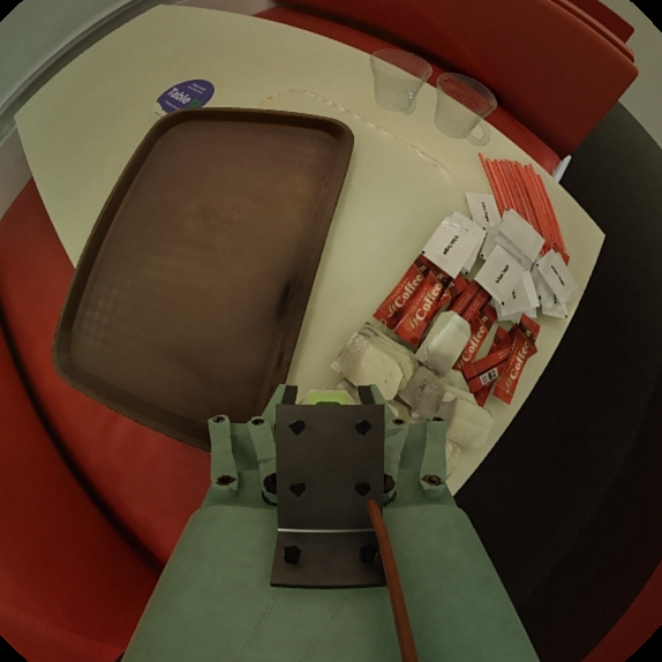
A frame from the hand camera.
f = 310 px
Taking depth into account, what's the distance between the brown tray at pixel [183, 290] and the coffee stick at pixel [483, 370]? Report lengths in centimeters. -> 32.6 centimetres
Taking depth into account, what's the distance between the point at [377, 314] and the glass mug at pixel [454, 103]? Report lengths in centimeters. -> 28.5 centimetres
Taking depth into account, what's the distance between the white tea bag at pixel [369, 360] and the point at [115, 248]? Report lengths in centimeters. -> 33.9 centimetres
